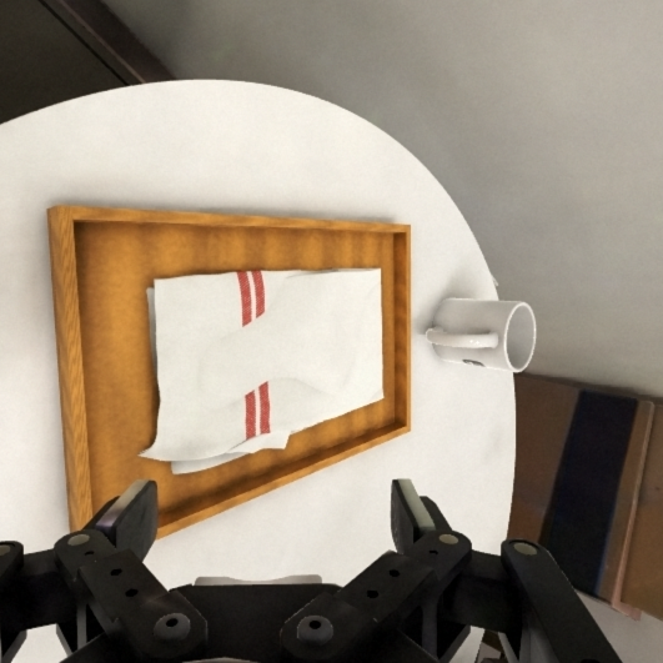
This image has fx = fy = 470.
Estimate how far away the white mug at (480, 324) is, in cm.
56.3
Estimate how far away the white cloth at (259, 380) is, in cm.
38.8
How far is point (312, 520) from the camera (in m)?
0.468
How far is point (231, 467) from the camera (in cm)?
39.0
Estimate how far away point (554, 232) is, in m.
0.936
